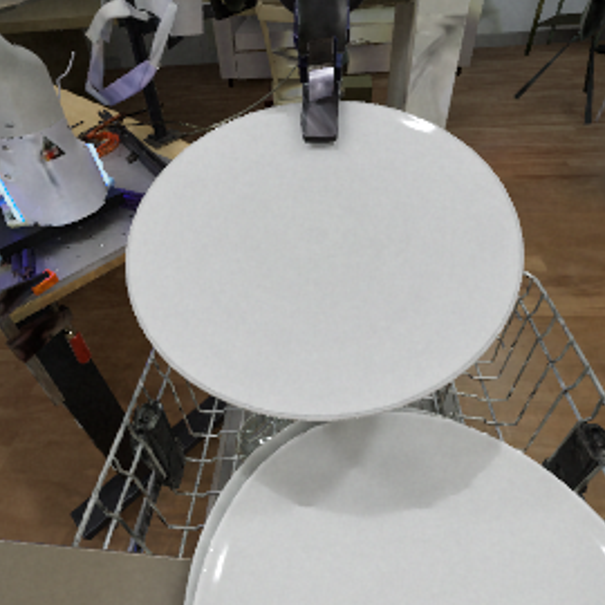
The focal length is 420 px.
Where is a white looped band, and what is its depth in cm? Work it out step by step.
Pixel: (182, 16)
Edges: (87, 37), (203, 31)
Size in pixels = √((203 - 87)² + (37 - 31)²) = 116 px
Real size ≈ 23.4 cm
Distance from the camera = focal length × real size / size in pixels = 420 × 23.4 / 116 = 84.7 cm
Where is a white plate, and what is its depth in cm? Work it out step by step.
Pixel: (234, 274)
Edges: (125, 261), (523, 261)
Size in pixels = 523 - 125 = 398 px
Real size ≈ 19.7 cm
Distance from the camera = focal length × real size / size in pixels = 420 × 19.7 / 398 = 20.8 cm
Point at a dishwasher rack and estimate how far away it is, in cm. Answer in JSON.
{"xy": [590, 453], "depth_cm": 42.7}
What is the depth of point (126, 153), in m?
0.943
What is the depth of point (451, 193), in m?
0.228
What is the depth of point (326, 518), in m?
0.220
